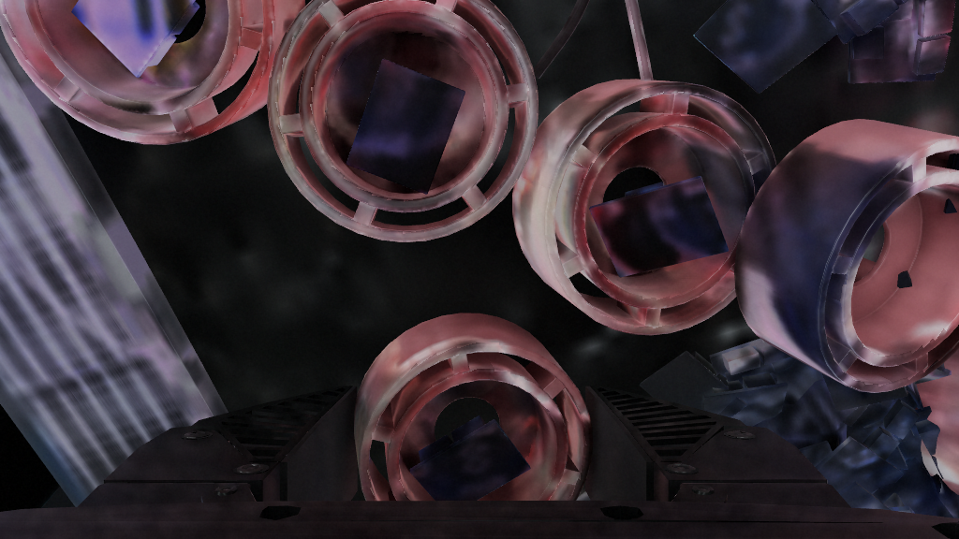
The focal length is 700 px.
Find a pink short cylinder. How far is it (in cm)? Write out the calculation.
Location: (490, 458)
Edges: (355, 406), (587, 406)
Apparent span = 587 - 355 = 232 px
True span ≈ 5.5 cm
Depth = focal length · true span / apparent span = 700 · 5.5 / 232 = 16.6 cm
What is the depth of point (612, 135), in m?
0.144
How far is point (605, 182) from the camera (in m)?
0.161
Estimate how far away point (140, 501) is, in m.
0.096
